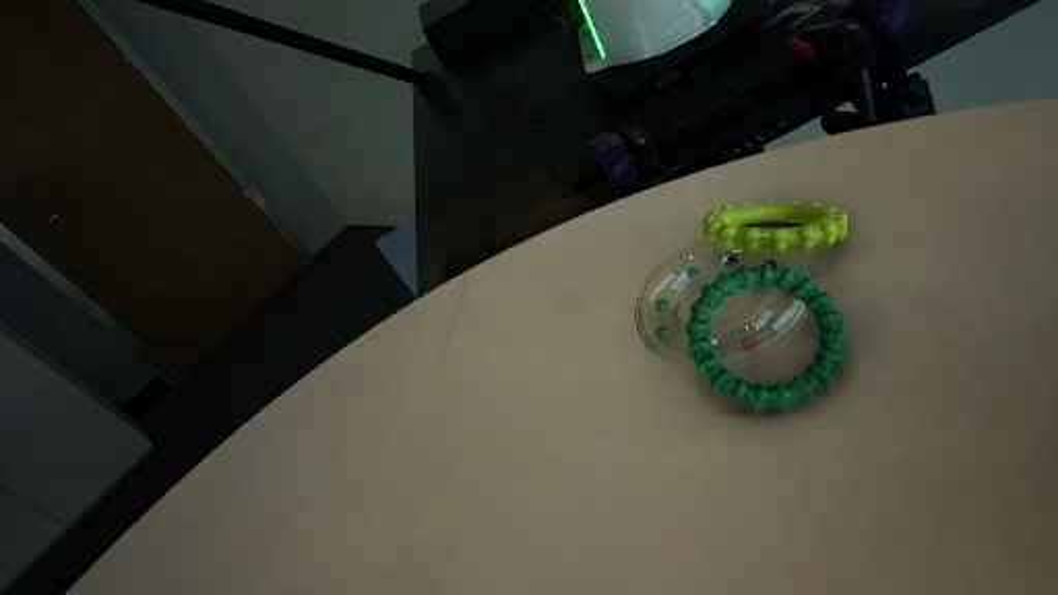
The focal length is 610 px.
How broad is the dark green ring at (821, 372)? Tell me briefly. Just about 61 mm.
